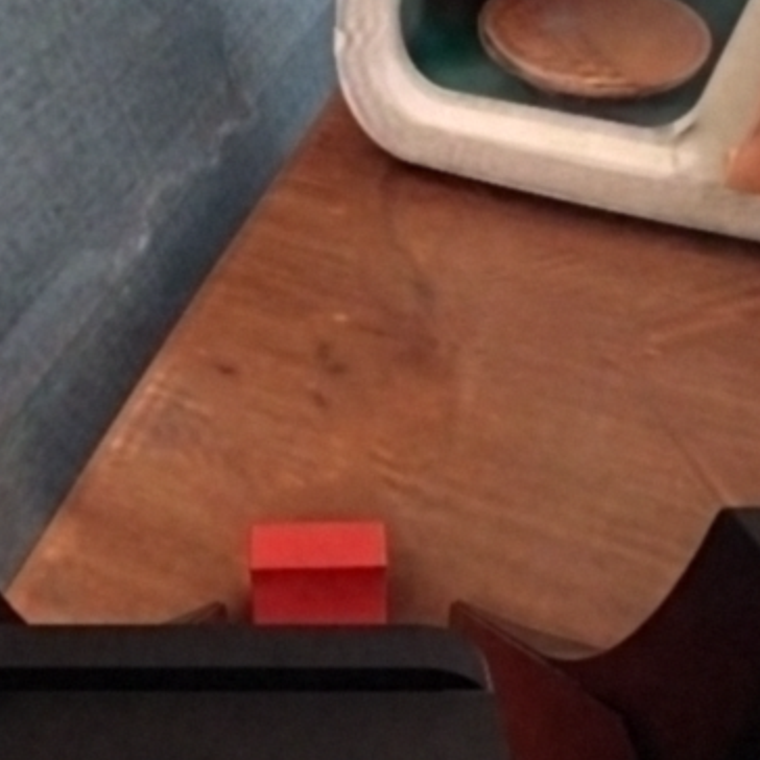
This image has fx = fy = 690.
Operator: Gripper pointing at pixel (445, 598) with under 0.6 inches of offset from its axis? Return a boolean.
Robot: False
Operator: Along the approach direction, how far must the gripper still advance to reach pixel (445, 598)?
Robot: 0.3 inches from the fingertips.
